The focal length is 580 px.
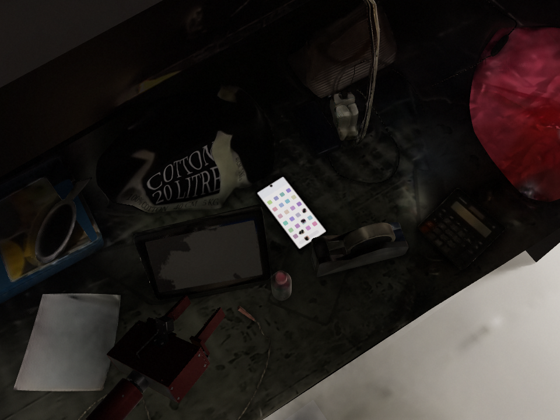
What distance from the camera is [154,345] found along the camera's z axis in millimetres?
968

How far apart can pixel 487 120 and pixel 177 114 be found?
0.679m

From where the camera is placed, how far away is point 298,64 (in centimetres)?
136.1

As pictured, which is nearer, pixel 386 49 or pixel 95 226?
pixel 95 226

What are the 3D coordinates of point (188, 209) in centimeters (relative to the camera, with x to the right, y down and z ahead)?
(-20.2, -0.2, 126.4)

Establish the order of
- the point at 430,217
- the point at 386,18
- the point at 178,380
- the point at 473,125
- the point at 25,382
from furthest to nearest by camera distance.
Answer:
the point at 386,18 > the point at 473,125 > the point at 430,217 > the point at 25,382 > the point at 178,380

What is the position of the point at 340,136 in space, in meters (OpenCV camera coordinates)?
(0.136, -0.168, 1.323)

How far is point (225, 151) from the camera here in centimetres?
121.6

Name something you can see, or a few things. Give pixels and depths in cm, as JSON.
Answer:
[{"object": "black cotton bag", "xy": [184, 155], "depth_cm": 118.6}, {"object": "black tablet", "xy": [172, 262], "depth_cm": 114.0}, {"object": "calculator", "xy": [471, 230], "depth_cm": 122.4}, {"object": "small pink-capped bottle", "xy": [277, 290], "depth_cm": 111.8}, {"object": "pink plastic bag", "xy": [538, 108], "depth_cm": 126.1}, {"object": "dark rectangular slab", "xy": [318, 129], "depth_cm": 132.7}]

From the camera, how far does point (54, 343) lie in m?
1.150

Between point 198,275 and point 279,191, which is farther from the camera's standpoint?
point 279,191

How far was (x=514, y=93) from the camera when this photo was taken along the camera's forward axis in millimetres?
1325

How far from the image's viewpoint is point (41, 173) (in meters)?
1.263

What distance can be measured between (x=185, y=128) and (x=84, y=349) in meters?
0.487

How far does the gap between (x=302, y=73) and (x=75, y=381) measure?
0.831 metres

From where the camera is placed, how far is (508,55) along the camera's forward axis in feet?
4.395

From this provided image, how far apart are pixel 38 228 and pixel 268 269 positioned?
500 millimetres

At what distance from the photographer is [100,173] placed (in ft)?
3.969
